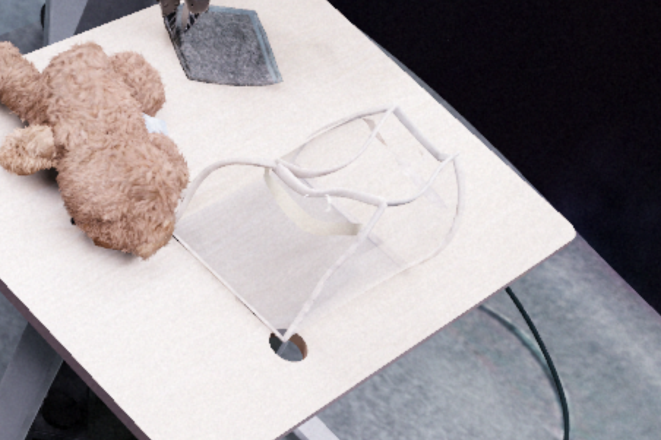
1. Could you tell me whether the clear bag would fit into a gap 0.1 metres wide? Answer yes or no.
no
2. Find the distance between the brown teddy bear and the camera. Round it. Use a full sentence.
The distance from the camera to the brown teddy bear comes out to 2.0 metres.
3. What's the overall length of the clear bag? Round it. Use a full sentence.
Tip to tip, the clear bag measures about 0.3 metres.
4. So how far away from us is the clear bag in this picture? Round it. Use a full sentence.
In this image, the depth of the clear bag is roughly 2.0 metres.
